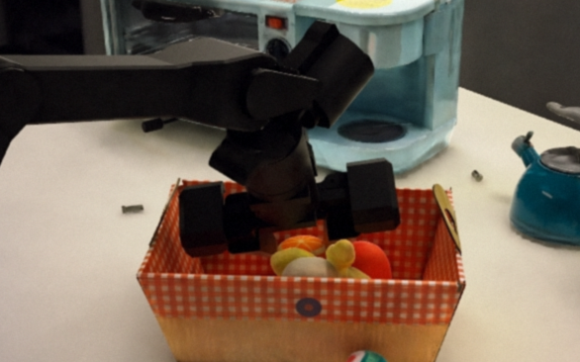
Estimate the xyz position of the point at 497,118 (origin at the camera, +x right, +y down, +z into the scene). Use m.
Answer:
(0.293, -0.089, 1.363)

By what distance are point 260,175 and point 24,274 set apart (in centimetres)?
36.0

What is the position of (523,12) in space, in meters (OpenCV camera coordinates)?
(0.453, -0.328, 1.879)

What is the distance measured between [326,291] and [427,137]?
0.470 metres

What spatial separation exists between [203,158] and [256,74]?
1.936 ft

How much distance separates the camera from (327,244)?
2.796 ft

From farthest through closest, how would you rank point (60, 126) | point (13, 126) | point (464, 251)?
point (60, 126) > point (464, 251) > point (13, 126)

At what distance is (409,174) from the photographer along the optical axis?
1186 millimetres

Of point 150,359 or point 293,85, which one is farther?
point 150,359

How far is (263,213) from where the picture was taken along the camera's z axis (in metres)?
0.788

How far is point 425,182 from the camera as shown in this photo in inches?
45.81

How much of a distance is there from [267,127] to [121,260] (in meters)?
0.347

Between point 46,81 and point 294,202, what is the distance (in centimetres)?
25.6

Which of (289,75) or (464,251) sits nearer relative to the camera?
(289,75)

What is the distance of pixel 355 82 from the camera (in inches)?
29.60

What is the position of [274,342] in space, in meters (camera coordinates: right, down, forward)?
(-0.013, 0.133, 0.794)

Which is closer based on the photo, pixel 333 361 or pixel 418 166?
pixel 333 361

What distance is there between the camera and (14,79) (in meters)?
0.550

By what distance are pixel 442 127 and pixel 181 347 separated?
0.538m

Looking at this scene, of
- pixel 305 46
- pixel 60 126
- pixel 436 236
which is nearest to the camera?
pixel 305 46

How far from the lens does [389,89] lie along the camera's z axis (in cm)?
123.7

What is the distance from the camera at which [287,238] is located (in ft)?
3.030

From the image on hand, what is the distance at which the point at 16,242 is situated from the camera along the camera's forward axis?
1.038 metres
